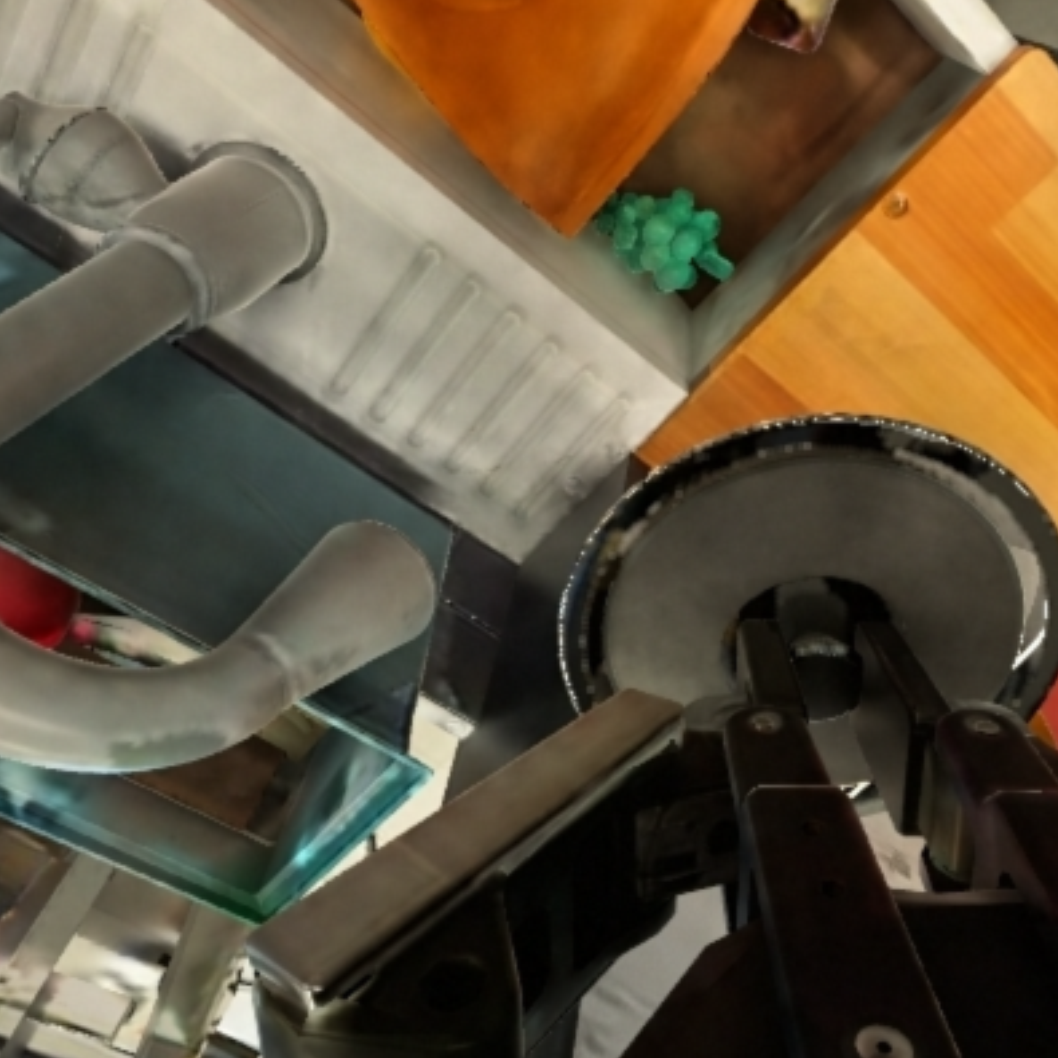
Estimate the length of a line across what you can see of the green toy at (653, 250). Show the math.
Actual size ≈ 3.8 cm
Edges: (632, 272), (693, 211)
Size in pixels = √((693 - 632)² + (272 - 211)²) = 86 px
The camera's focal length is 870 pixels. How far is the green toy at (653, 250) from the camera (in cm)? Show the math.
Distance = focal length × actual size / size in pixels = 870 × 3.8 / 86 = 38.4 cm
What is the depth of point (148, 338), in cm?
23.6
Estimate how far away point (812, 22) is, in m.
0.321
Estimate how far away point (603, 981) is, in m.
0.251
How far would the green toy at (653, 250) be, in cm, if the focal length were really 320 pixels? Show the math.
Distance = focal length × actual size / size in pixels = 320 × 3.8 / 86 = 14.1 cm
